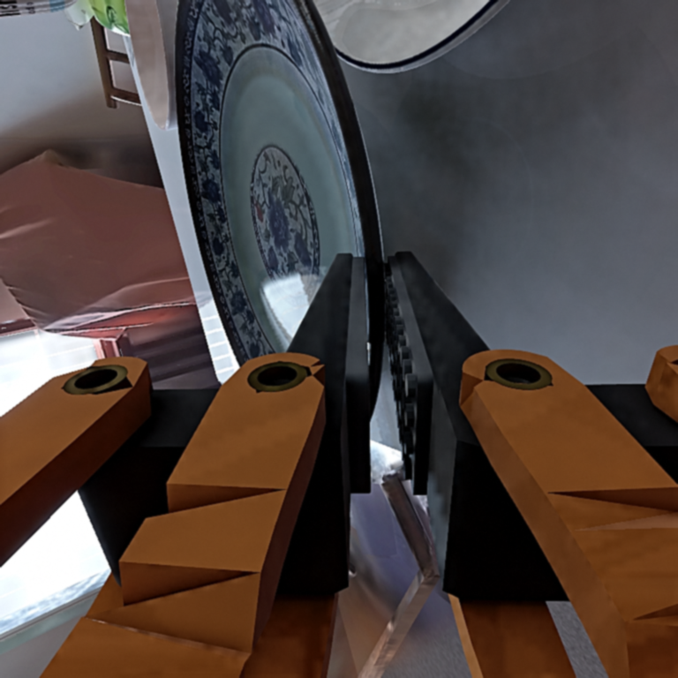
Prompt: Camera-to-wooden chair at pixel 107,69 range?
A: 51 inches
B: 34 inches
Response: A: 51 inches

Prompt: Need depth of the spot at 436,177 from the camera. Round it.
Response: 7 inches.

Prompt: Compare the depth of the spot at 527,666 and the spot at 356,230. Which is farther?
A: the spot at 527,666
B: the spot at 356,230
Response: B: the spot at 356,230

Prompt: Which of these two is further from the camera: the spot at 355,487, the spot at 396,83?
A: the spot at 396,83
B: the spot at 355,487
Response: A: the spot at 396,83

Prompt: How much is the distance from the wooden chair at pixel 107,69 to the spot at 396,83?
A: 17 inches
B: 32 inches
C: 61 inches
Response: C: 61 inches

Prompt: I need to know if the spot at 569,139 is closer than 7 inches to the camera.
A: No
B: Yes
Response: B: Yes

Prompt: Say the depth of the spot at 513,64.
A: 8 inches
B: 5 inches
Response: B: 5 inches

